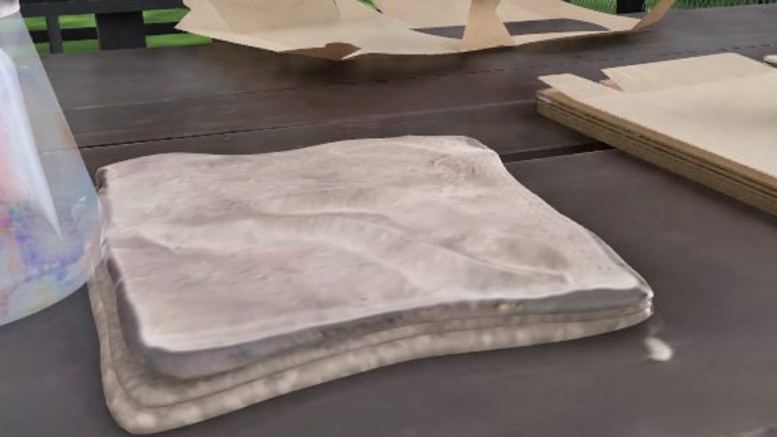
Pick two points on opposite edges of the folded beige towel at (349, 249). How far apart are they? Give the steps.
True span ≈ 17.4 cm
Edges: (92, 307), (549, 205)
Apparent span = sqrt((549 - 92)^2 + (307 - 205)^2) = 468 px
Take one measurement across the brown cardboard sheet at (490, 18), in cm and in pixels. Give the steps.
True span ≈ 41.0 cm
Edges: (174, 28), (664, 14)
Apparent span = sqrt((664 - 174)^2 + (28 - 14)^2) = 490 px
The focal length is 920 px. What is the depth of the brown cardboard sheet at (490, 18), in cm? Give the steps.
Distance = focal length * true span / apparent span = 920 * 41.0 / 490 = 77.0 cm
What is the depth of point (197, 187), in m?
0.383
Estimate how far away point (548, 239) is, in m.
0.339
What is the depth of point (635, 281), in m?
0.306
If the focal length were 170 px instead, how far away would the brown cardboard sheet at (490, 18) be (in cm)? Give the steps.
Distance = focal length * true span / apparent span = 170 * 41.0 / 490 = 14.2 cm
